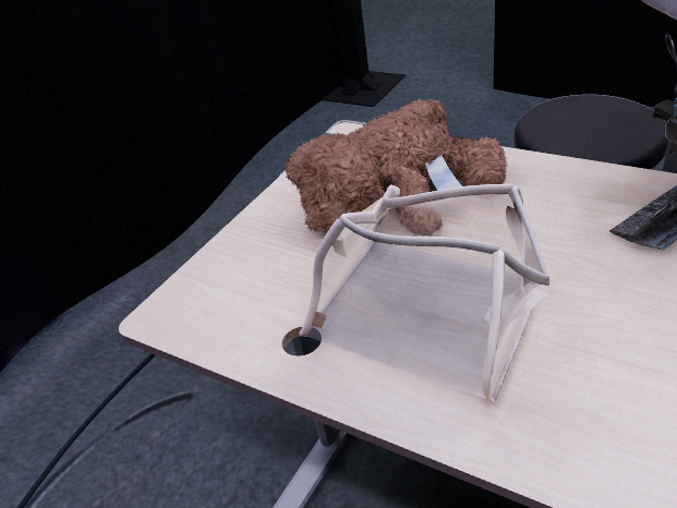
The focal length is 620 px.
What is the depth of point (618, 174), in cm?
95.0
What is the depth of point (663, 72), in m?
2.222
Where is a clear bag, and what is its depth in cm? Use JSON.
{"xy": [455, 279], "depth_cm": 57.5}
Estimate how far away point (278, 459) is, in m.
1.343
